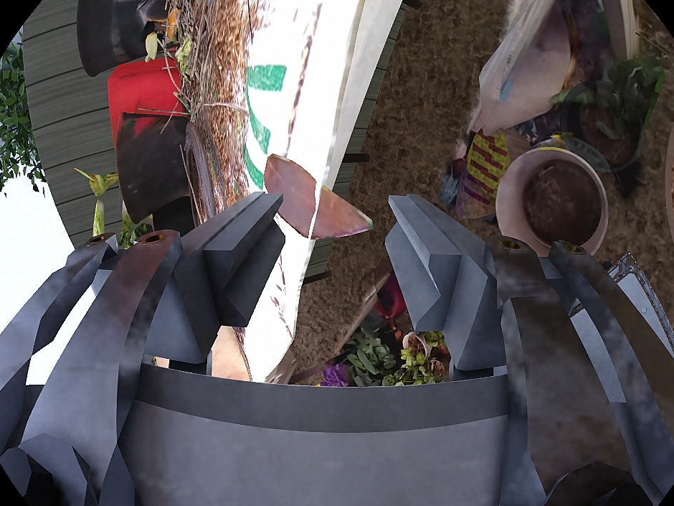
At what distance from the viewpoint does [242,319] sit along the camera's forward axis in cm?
6.3

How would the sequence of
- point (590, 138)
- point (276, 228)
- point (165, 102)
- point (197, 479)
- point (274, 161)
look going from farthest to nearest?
point (165, 102)
point (590, 138)
point (274, 161)
point (276, 228)
point (197, 479)

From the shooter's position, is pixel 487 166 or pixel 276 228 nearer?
pixel 276 228

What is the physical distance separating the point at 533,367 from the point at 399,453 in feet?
0.05

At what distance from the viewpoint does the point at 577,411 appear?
0.01m

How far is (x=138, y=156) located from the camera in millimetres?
377

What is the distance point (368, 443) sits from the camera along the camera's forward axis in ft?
0.06

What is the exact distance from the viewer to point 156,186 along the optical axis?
0.43 meters

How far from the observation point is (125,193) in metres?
0.38

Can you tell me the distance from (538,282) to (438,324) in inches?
1.25

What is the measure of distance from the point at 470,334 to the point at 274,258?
0.223 feet

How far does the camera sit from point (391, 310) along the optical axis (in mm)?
1169

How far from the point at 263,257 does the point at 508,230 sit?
0.65 meters

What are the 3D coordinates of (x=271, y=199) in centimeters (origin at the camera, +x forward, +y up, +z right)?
(9.6, 1.9, -2.4)

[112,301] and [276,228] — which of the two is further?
[276,228]

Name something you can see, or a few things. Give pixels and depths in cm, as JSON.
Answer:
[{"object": "brown dry leaf", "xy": [297, 199], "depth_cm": 13.4}, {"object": "dark plant", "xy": [600, 135], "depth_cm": 33.6}, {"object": "wire coil", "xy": [193, 136], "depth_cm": 25.6}]

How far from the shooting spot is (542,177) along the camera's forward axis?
1.805ft

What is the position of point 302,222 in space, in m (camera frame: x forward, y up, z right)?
(0.139, 0.016, -0.018)
